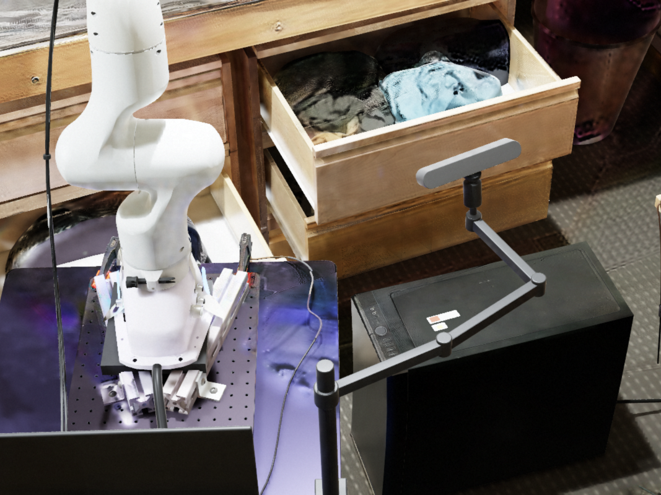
I'd like to know the distance between the surface at (575, 86) and the surface at (526, 112).
Best guess: 0.12 meters.
How much is the distance from the surface at (451, 483) to the surface at (220, 32)?
Approximately 1.10 meters.
Check whether the surface at (69, 348) lies at a greater depth than the surface at (424, 152). Answer yes or no.
no
Tell me how far into the scene the surface at (575, 86) sits, measured from the camera.
It's roughly 2.87 meters from the lens.
